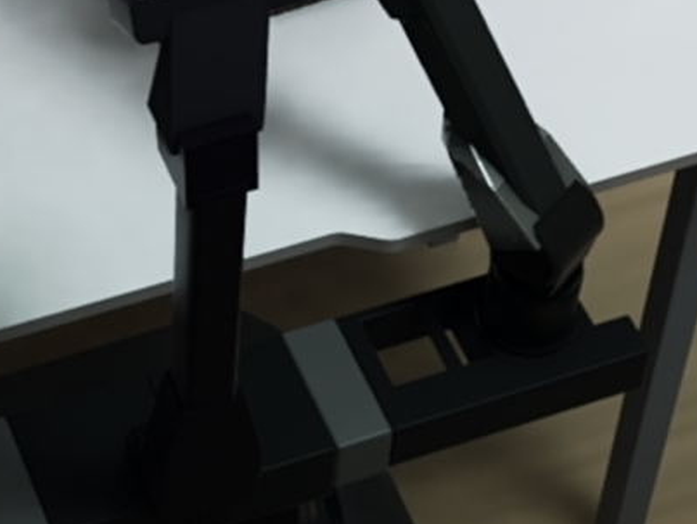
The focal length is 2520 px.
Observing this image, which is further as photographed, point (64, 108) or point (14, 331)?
point (64, 108)

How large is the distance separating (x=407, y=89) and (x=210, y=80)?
0.563 metres

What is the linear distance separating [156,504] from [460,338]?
0.347m

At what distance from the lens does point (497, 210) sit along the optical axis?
2054 mm

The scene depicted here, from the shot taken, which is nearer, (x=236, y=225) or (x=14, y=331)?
(x=236, y=225)

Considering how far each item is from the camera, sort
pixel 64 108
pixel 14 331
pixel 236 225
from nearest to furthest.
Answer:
pixel 236 225 < pixel 14 331 < pixel 64 108

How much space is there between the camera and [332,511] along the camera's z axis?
223.2 cm

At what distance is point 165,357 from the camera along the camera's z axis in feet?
8.507

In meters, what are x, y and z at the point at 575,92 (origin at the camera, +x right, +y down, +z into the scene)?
(0.201, -0.151, 2.247)

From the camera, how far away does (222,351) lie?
1.889 m

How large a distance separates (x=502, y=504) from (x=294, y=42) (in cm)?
78.4

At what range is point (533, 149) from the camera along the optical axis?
2049 mm

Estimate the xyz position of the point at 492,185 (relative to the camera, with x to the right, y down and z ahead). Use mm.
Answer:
(116, -62, 2042)

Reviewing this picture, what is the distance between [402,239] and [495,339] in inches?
5.04

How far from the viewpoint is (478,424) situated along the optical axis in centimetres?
216.9

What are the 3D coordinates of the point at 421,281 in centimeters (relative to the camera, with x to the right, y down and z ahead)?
(8.8, 2.3, 305.4)

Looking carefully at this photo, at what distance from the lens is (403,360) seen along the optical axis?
2.976m

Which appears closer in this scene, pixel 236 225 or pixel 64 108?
pixel 236 225

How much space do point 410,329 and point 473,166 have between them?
239 mm

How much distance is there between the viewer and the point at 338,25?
7.498ft

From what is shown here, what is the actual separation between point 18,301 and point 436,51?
0.403 metres

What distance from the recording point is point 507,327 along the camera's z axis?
2.162 metres

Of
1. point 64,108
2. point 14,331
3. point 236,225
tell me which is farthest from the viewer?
point 64,108
